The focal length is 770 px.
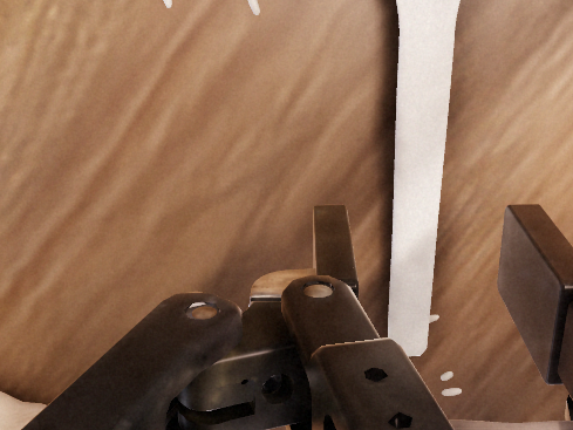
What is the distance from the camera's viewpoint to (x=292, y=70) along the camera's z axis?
0.189 metres

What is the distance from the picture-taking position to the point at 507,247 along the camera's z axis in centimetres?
16.3

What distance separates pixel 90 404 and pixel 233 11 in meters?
0.115

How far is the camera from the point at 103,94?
19.1 centimetres

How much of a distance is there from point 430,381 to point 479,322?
0.021m

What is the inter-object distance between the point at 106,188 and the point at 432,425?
0.131m

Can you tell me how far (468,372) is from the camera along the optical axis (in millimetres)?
211

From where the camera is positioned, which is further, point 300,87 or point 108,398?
point 300,87

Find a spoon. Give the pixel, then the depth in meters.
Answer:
(418,199), 0.190 meters

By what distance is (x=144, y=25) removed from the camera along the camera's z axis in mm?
186

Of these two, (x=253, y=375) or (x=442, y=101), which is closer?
(x=253, y=375)

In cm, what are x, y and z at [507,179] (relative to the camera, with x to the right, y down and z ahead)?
(5.6, -0.9, 19.6)

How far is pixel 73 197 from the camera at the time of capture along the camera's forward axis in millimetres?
198

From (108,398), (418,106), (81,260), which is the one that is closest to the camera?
(108,398)

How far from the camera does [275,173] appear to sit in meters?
0.196

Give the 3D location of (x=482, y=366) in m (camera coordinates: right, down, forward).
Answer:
(0.053, 0.041, 0.211)

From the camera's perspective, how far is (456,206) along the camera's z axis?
19.8cm
